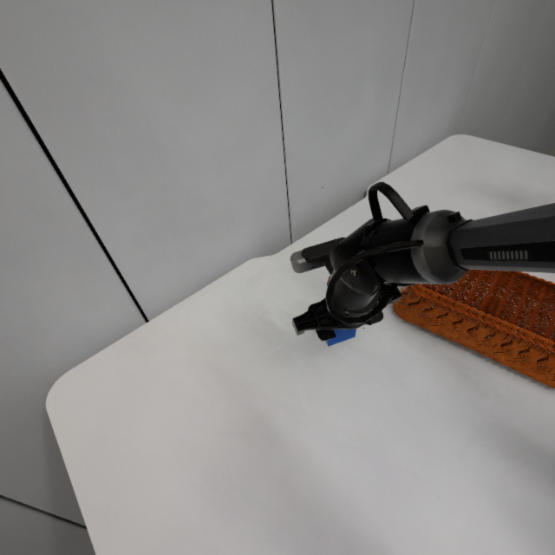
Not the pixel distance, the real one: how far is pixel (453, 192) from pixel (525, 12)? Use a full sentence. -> The Euclidean distance from pixel (453, 192) to pixel (525, 12) measures 70.6 cm.
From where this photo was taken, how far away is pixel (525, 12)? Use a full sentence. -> The distance from the camera to pixel (525, 12) is 106.2 cm.
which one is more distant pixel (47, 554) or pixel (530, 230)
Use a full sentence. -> Between pixel (47, 554) and pixel (530, 230), the greater distance from the camera belongs to pixel (47, 554).
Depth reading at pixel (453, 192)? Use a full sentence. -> The camera is separated from pixel (453, 192) by 89.9 cm.
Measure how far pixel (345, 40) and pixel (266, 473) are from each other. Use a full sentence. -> The actual distance between pixel (345, 40) and pixel (266, 473) is close to 77.4 cm.
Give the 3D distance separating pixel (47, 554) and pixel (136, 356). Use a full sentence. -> distance from pixel (47, 554) to pixel (136, 356) is roughly 68.2 cm
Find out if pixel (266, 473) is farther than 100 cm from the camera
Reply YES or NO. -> NO
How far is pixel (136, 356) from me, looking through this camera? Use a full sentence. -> Measured from the camera, pixel (136, 356) is 61.7 cm away.
